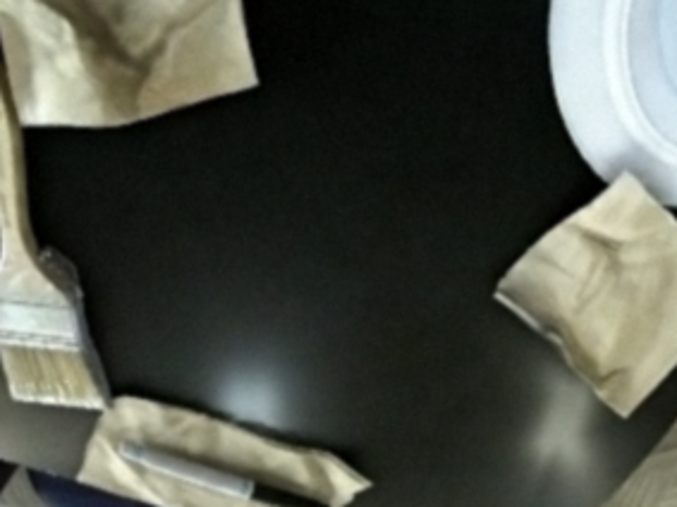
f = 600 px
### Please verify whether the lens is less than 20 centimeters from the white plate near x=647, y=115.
No.

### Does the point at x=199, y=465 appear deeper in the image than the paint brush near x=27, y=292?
Yes.

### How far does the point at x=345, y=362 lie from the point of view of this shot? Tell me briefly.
31.5 centimeters, roughly.

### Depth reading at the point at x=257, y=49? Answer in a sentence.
Its depth is about 22.5 centimeters.

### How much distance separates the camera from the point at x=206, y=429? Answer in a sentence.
It's 33.1 centimeters away.

